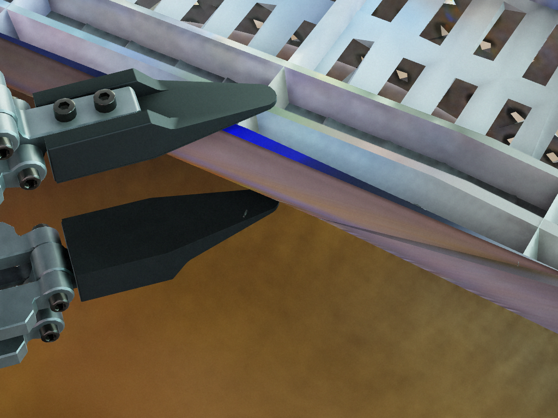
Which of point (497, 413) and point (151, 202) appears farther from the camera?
point (497, 413)

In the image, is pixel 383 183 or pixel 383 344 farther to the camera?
pixel 383 344

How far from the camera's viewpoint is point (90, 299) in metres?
0.379

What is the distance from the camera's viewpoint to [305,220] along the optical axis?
0.509 metres

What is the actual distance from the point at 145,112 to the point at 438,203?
78 mm

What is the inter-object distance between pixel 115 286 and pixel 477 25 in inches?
5.05

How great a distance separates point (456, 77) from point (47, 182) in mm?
192

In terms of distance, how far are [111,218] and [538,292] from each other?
12.1cm

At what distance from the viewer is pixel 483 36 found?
0.400m

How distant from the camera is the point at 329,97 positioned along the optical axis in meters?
0.373

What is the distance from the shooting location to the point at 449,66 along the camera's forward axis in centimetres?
39.0

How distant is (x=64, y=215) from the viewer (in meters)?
0.516

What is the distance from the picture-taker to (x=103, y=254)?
37.3 centimetres

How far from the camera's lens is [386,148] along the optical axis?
0.371m

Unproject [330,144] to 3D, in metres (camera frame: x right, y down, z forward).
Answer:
(0.013, -0.017, 0.360)

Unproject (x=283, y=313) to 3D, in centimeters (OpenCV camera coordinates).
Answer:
(0.1, 3.8, 50.1)

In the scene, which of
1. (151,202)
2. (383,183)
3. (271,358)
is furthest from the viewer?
(271,358)

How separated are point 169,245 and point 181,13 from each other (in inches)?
3.01

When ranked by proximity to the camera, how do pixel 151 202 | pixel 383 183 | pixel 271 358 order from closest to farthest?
pixel 383 183 → pixel 151 202 → pixel 271 358

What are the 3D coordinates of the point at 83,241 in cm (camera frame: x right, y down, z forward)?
(-5.3, 0.9, 37.6)

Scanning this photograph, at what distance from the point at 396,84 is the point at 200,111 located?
0.375m

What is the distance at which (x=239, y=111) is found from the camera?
0.348 metres

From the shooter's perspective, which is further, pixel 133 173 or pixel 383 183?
pixel 133 173
